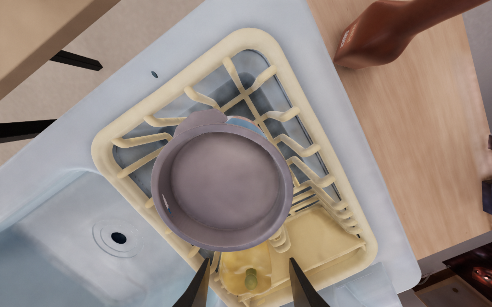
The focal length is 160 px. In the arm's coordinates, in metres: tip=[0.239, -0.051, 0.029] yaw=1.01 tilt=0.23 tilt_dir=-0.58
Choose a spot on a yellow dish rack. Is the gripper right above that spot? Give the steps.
Yellow dish rack: at (308, 232)
Where the gripper would land: (249, 260)
Error right in the image ≈ 0.052 m
Error up in the image ≈ 0.003 m
Image right, in the arm's axes = (cos(yaw), sin(yaw)) = (cos(1.01), sin(1.01)) = (0.532, 0.847)
Image up, in the arm's axes = (-sin(yaw), cos(yaw)) = (-0.847, 0.532)
Move = error right · image right + error up · image up = 0.052 · (0.532, 0.847) + 0.003 · (-0.847, 0.532) = (0.025, 0.046) m
Goal = tip + move = (0.239, -0.051) + (0.025, 0.046) = (0.264, -0.005) m
Distance to move = √(0.025² + 0.046²) = 0.052 m
Lined up (within 0.02 m)? 0.052 ≥ 0.02, so no
